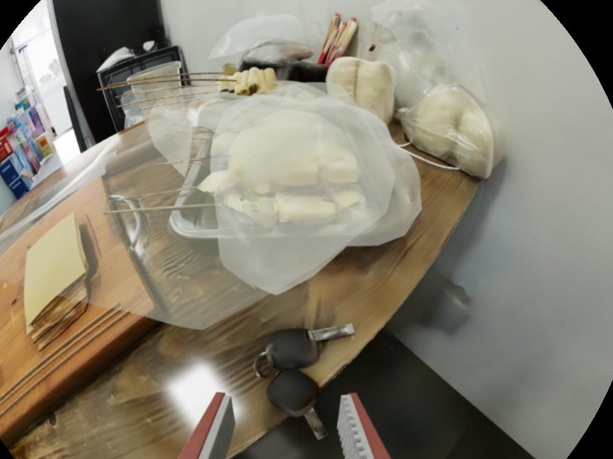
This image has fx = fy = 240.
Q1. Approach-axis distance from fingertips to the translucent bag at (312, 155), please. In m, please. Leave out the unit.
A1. 0.009

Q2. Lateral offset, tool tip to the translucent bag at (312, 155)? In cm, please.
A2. 1.1 right

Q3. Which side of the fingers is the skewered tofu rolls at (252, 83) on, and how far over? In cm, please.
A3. 4.8 left

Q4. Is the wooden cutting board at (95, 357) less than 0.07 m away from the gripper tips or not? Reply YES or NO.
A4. NO

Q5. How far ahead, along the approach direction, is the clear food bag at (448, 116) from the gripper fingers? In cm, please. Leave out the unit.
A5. 17.4

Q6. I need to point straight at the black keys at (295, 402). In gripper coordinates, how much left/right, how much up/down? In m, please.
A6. 0.005 right and 0.020 down

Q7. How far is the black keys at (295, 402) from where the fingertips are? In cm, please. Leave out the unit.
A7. 3.7

